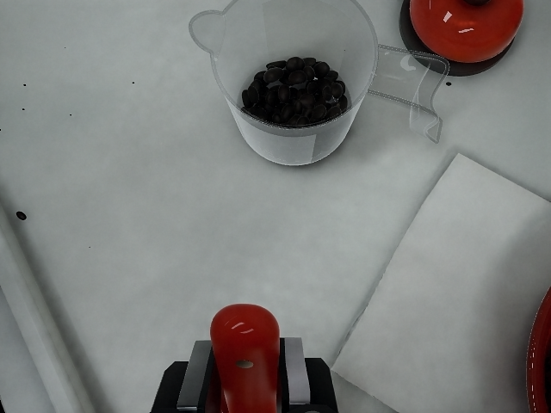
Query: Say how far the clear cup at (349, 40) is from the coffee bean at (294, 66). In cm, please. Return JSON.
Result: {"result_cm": 4.5}
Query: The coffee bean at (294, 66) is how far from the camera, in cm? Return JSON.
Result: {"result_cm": 37.0}
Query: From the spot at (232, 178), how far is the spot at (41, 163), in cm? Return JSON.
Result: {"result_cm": 11.6}
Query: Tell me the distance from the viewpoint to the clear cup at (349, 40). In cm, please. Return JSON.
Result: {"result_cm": 33.7}
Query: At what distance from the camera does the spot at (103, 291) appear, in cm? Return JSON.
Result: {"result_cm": 36.4}
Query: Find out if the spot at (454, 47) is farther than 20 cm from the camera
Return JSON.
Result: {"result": true}
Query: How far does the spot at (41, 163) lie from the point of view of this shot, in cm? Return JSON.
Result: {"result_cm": 38.3}
